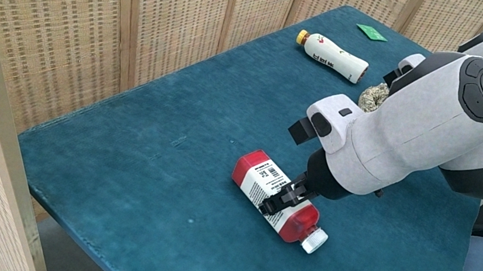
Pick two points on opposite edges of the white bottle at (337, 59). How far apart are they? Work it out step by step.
Real span ≈ 20.5 cm
Edges: (302, 37), (363, 75)
Span in the image = sqrt((363 - 302)^2 + (75 - 37)^2) = 72 px
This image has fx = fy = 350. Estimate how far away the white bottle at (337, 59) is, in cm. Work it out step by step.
Depth = focal length * real span / span in the image = 350 * 20.5 / 72 = 99.7 cm
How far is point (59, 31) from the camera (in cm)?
81.2
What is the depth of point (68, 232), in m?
0.49
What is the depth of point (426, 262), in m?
0.62
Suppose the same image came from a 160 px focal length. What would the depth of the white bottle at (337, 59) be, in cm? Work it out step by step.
Depth = focal length * real span / span in the image = 160 * 20.5 / 72 = 45.6 cm
